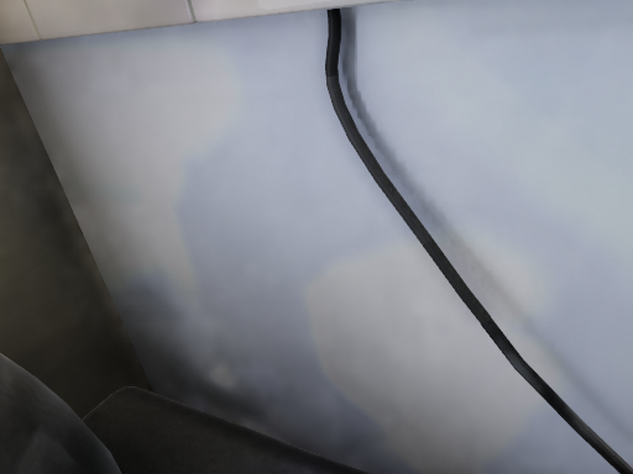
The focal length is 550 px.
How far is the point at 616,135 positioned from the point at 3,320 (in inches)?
19.53

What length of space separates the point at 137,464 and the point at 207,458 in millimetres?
53

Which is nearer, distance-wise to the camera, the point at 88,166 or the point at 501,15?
the point at 501,15

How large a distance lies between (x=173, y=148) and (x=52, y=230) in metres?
0.20

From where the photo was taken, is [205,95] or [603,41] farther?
[205,95]

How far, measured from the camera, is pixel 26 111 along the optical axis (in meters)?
0.48

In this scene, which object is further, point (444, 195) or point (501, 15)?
point (444, 195)

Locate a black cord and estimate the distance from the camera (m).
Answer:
[331,59], 0.269 m

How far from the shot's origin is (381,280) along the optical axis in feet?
1.12

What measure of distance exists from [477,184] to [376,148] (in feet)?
0.19

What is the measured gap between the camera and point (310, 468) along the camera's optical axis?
364 mm

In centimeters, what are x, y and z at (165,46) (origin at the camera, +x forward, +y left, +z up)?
(34.6, 9.6, 12.1)

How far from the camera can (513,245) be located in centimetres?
27.8

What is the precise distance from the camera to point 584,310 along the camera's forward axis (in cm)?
27.4

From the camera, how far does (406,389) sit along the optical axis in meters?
0.38

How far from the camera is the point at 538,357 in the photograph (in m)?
0.30

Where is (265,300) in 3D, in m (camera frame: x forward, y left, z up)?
(0.424, 0.040, -0.049)

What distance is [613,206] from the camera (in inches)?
9.46
